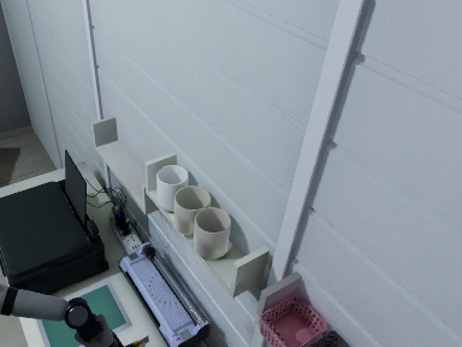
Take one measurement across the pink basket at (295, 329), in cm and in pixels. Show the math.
Physical span ≈ 11.3 cm
Edges: (269, 343), (311, 307)
Apparent span = √((311 − 269)² + (343 − 307)²) = 55 px
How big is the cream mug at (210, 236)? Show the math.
Physical span ≈ 12.4 cm
Edges: (208, 258), (214, 207)
Apparent span = √((214 − 208)² + (258 − 207)²) = 51 px
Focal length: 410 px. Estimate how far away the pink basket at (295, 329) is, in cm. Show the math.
Distance = focal length × physical span / apparent span = 410 × 11.3 / 55 = 84.2 cm
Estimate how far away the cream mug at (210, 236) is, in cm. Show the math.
Distance = focal length × physical span / apparent span = 410 × 12.4 / 51 = 99.7 cm
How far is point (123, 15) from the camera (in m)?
1.165
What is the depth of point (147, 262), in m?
1.450
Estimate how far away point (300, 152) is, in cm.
71.1
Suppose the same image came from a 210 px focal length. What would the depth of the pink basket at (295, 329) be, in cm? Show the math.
Distance = focal length × physical span / apparent span = 210 × 11.3 / 55 = 43.1 cm
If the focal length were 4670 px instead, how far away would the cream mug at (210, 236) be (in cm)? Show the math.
Distance = focal length × physical span / apparent span = 4670 × 12.4 / 51 = 1135.5 cm
